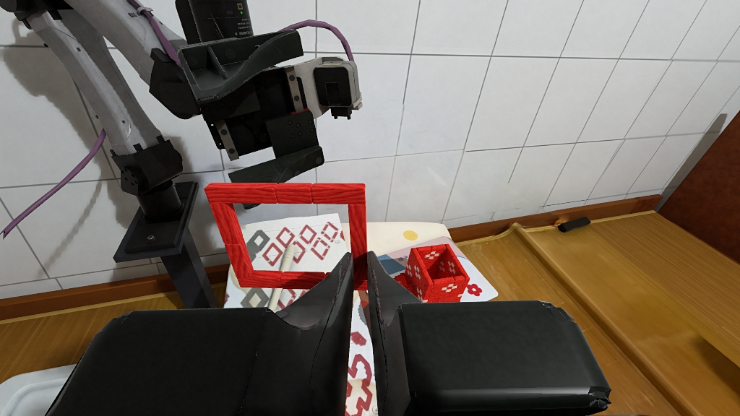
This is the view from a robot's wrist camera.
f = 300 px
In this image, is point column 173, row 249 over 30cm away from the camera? yes
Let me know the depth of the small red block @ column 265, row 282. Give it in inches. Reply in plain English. The small red block @ column 265, row 282 is at a depth of 6.3in.
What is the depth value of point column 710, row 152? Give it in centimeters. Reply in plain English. Point column 710, row 152 sits 118.1cm from the camera.
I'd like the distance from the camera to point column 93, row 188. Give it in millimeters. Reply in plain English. The z-distance from the camera to point column 93, row 188 is 662mm.
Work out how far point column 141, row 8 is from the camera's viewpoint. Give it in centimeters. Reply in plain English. In this image, the depth of point column 141, row 8 is roughly 35.2cm.
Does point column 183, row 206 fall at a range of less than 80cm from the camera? yes
